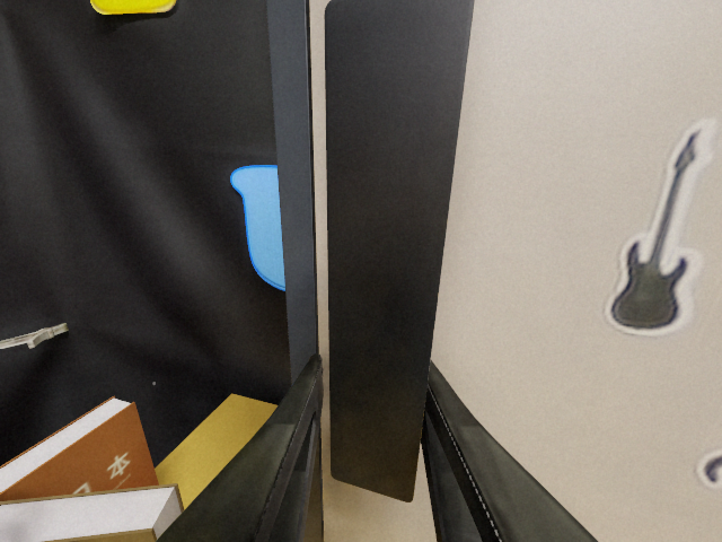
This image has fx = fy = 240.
I'm trying to figure out if point (x=420, y=316) or point (x=119, y=228) is closer to the camera. Which? Answer in JSON.
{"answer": "point (x=420, y=316)"}
Point (x=413, y=477) — depth? Give it in inches. Answer in JSON.
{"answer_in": 3.1}
Work out how far point (x=695, y=103) is from point (x=633, y=8). Give it in inches. Answer in JSON.
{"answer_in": 1.2}
How far is point (x=534, y=408) from me, looking through this camera? Give it in inches. Answer in JSON.
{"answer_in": 3.9}
Depth reading at point (x=675, y=370)? Give it in inches. Answer in JSON.
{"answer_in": 3.2}
How far does the camera sit from point (x=633, y=8)? Give it in inches. Answer in JSON.
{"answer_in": 2.5}
